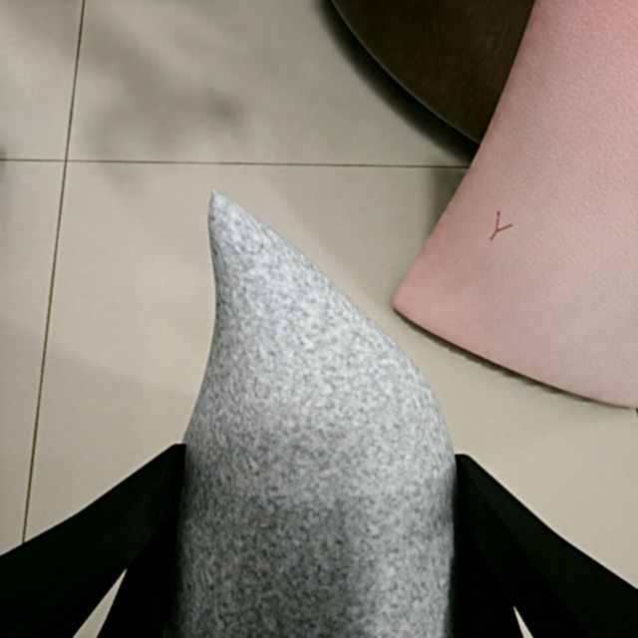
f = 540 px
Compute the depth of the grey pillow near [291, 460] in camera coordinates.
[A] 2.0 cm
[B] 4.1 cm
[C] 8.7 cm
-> [C] 8.7 cm
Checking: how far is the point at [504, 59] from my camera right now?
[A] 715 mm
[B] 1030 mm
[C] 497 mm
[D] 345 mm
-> [C] 497 mm
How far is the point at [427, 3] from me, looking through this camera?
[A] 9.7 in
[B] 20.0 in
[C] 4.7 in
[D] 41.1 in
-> [B] 20.0 in
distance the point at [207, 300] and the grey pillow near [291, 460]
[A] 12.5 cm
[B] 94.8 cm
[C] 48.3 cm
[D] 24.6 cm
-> [C] 48.3 cm
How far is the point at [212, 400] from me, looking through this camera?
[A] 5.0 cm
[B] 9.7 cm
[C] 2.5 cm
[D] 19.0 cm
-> [B] 9.7 cm
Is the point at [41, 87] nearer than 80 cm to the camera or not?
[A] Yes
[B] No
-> [A] Yes
